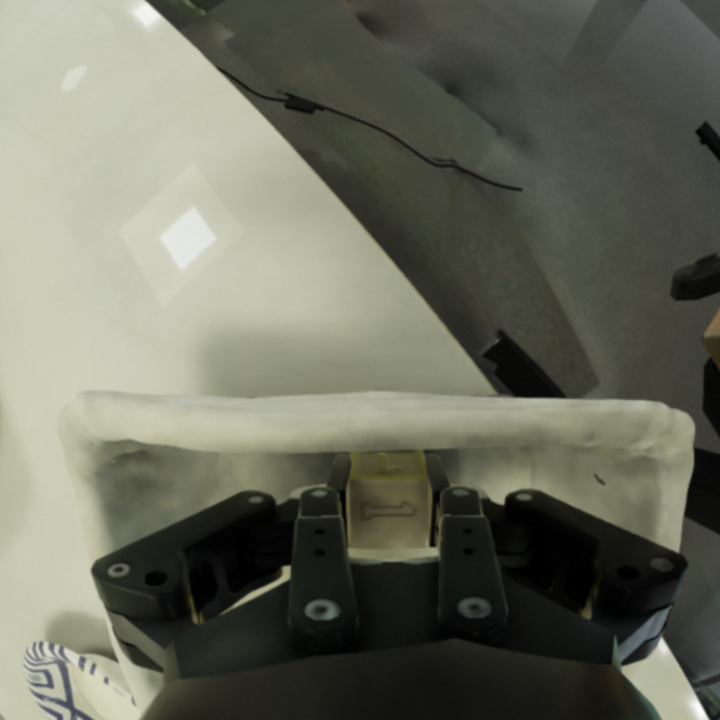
Q1. I want to know how far the spot at pixel (54, 674) is from the camera. Answer in a sentence.
A1. Its depth is about 0.17 m.

Q2. Find how much deeper the spot at pixel (173, 235) is than the spot at pixel (329, 547) in this image. Answer in a sentence.
A2. The spot at pixel (173, 235) is farther by 0.11 m.

Q3. what depth is the spot at pixel (375, 356) at
Answer in a sentence.
A3. It's about 0.18 m away.

